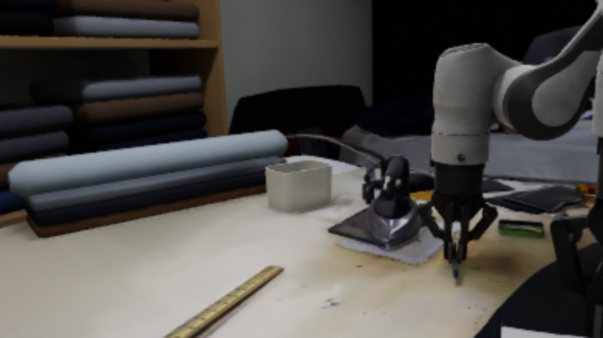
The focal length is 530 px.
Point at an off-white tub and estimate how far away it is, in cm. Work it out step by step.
Position in the image: (291, 195)
Endpoints: (267, 189), (332, 183)
Apparent size = sqrt((332 - 267)**2 + (189 - 183)**2) = 65 px
True size ~ 15.6 cm
Distance = focal length * true size / apparent size = 530 * 15.6 / 65 = 127.2 cm
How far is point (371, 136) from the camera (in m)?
2.291
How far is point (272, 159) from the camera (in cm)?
142.0
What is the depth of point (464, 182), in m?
0.808
